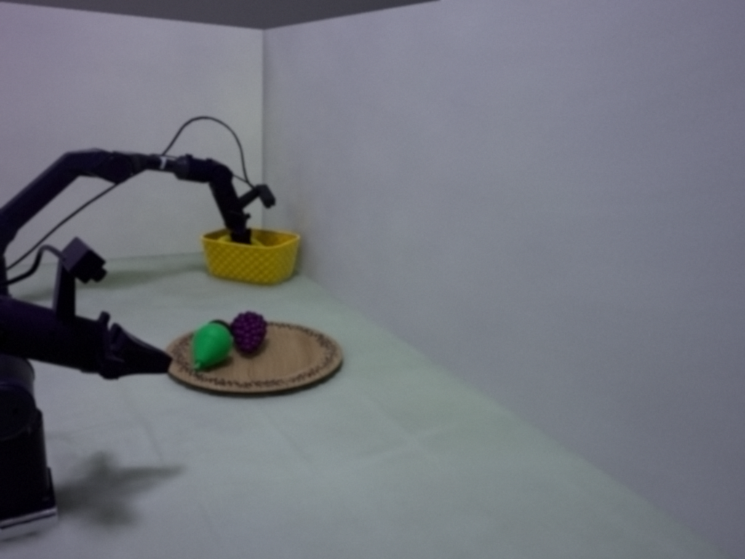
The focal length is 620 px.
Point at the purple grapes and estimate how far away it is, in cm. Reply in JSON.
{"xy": [251, 332], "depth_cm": 111.4}
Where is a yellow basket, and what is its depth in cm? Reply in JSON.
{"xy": [245, 262], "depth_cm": 150.8}
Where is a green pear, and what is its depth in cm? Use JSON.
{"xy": [214, 343], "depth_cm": 104.1}
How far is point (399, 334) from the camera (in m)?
1.248
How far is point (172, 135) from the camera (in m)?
1.683
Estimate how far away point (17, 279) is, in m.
0.762
